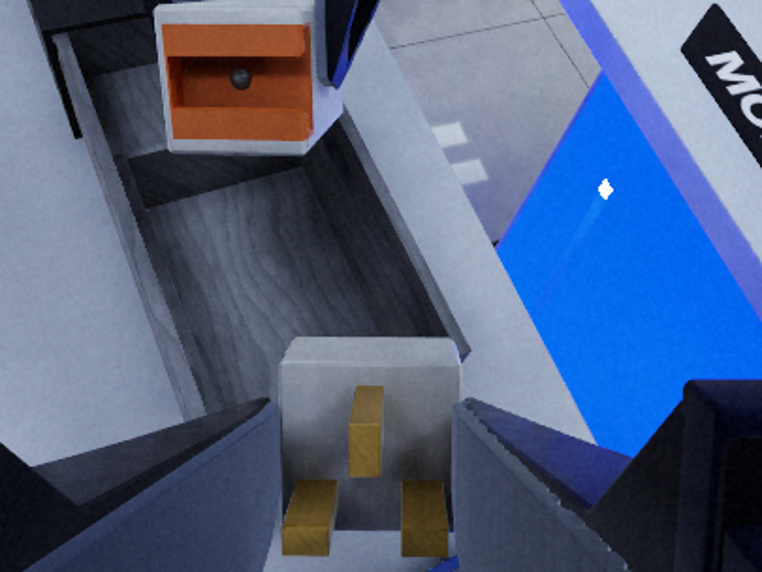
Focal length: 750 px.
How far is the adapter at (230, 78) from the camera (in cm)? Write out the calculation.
Real size: about 2.8 cm
Edge pixels: (159, 78), (317, 78)
Apparent size = 317 - 159 = 158 px
Depth = focal length * real size / apparent size = 750 * 2.8 / 158 = 13.3 cm
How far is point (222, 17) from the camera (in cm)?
12.9
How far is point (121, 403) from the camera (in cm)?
20.6
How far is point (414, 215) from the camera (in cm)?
25.2
